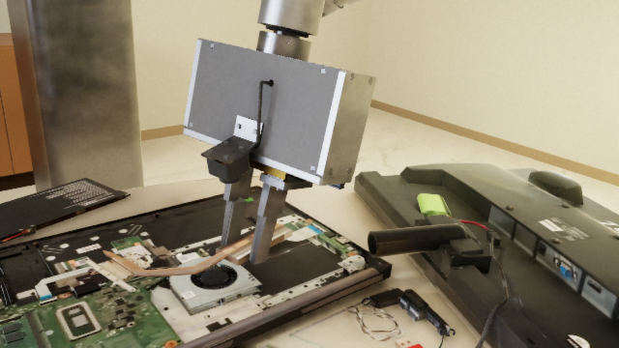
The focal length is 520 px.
estimated depth of the black laptop battery near (76,200) (mm) ... 645
the copper heat pipe heatsink near (240,252) compared to pixel (548,233), nearer ... copper heat pipe heatsink near (240,252)
greater camera distance (pixel (77,134), pixel (377,252)) ... pixel (77,134)
